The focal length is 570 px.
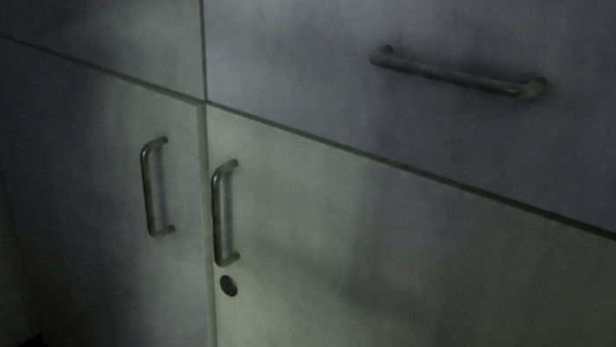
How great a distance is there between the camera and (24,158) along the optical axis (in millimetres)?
781

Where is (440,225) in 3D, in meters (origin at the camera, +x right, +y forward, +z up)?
(0.095, 0.410, -0.037)

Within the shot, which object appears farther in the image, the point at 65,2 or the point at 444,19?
the point at 65,2

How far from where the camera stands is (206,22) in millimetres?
484

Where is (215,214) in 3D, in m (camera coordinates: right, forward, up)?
(-0.083, 0.516, -0.037)

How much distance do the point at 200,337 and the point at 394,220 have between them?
1.053 feet

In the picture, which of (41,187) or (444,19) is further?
(41,187)

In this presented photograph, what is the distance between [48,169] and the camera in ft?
2.449

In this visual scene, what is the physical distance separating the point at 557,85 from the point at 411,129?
10.1 centimetres

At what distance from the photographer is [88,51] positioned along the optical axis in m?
0.602

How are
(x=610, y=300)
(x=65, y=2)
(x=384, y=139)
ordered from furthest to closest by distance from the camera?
(x=65, y=2), (x=384, y=139), (x=610, y=300)

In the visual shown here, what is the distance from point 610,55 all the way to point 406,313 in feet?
0.800

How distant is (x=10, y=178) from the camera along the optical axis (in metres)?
0.837

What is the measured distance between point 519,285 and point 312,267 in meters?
0.182

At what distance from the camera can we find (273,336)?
1.896 feet

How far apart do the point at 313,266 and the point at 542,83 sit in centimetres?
25.6

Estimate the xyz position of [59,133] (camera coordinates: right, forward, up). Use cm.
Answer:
(-30.0, 69.2, 4.8)

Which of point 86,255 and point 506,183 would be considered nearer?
point 506,183

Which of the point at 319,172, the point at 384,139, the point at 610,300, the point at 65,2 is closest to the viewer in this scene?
the point at 610,300

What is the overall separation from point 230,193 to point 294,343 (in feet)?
0.523

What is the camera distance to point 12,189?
844mm

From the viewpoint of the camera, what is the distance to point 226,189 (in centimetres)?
54.2

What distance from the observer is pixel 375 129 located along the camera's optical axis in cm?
41.8
